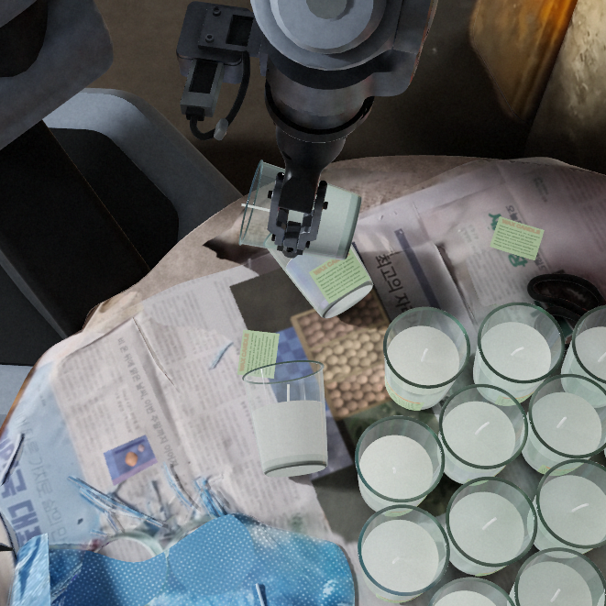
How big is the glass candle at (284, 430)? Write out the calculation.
Physical size ≈ 9.6 cm
Edges: (282, 362), (287, 476)
Size in the image = √((287 - 282)² + (476 - 362)²) = 114 px
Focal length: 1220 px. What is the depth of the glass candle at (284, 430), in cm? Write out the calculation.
Depth = focal length · physical size / size in the image = 1220 · 9.6 / 114 = 102.7 cm
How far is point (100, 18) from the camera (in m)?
1.025
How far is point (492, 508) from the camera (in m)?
0.960
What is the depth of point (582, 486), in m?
0.966
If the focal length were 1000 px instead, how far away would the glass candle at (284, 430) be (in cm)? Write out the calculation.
Depth = focal length · physical size / size in the image = 1000 · 9.6 / 114 = 84.2 cm
